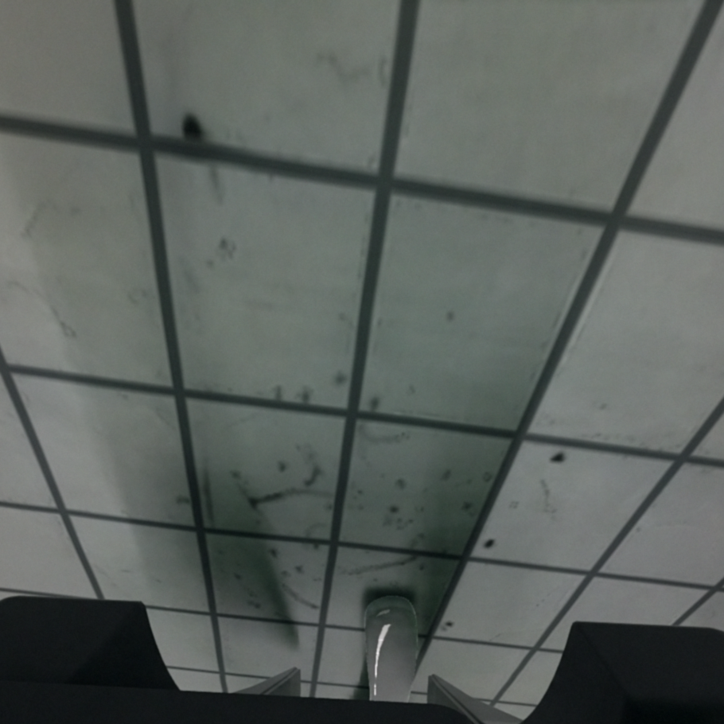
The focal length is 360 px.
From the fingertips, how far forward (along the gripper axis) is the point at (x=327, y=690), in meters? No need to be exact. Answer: Along the gripper's pointing direction, the point at (x=327, y=690) lies ahead of the fingertips by 0.02 m.
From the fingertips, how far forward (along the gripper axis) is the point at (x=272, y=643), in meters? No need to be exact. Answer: Along the gripper's pointing direction, the point at (x=272, y=643) lies ahead of the fingertips by 0.01 m.
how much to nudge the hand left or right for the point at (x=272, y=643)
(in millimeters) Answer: In the left-right direction, the point at (x=272, y=643) is displaced from the claw by 35 mm left.
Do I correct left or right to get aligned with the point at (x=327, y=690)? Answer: Measured against the claw, the point at (x=327, y=690) lies left.
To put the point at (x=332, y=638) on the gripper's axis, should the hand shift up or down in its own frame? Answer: For pointing at the point at (x=332, y=638), the required vertical shift in the end effector's frame is up.
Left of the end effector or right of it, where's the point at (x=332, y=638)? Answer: With the gripper as reference, the point at (x=332, y=638) sits to the left.
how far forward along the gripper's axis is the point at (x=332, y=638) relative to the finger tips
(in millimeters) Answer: The axial distance from the jaws to the point at (x=332, y=638) is 8 mm.
